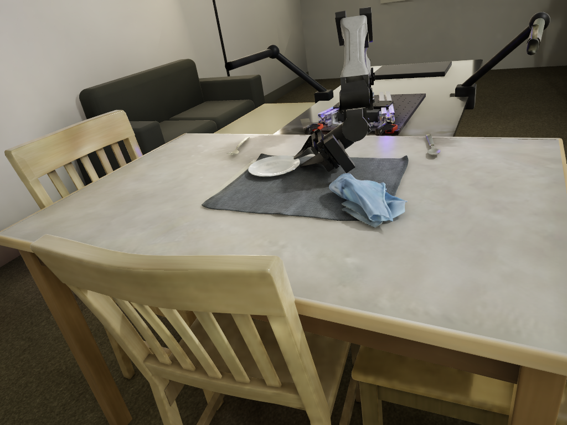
How far is it from the blue cloth @ 370,202 over to the dark rectangular slab @ 427,72? [centimeters] Reply in plain English.
The vector from the blue cloth @ 370,202 to the dark rectangular slab @ 427,72 has a length of 138 cm.
Are the camera and the white plate @ 288,161 separated by more than 200 cm?
No
When you look at this picture and think about how far things are from the camera, which would you say is nearer, the blue cloth @ 370,202 or the chair @ 70,145? Reply in plain English.
Of the blue cloth @ 370,202 and the chair @ 70,145, nearest the camera position is the blue cloth.
Is the dark rectangular slab @ 427,72 farther from the camera than the point at 36,274?
Yes
Now find how far the point at 36,274 is from the white plate @ 288,161. [centimeters] Reply in plain English.
The straight-line distance between the white plate @ 288,161 and the point at 36,274 is 72 cm.
Depth to the point at 221,415, please. [centimeters] Reply in plain English.
The depth of the point at 221,415 is 136 cm.
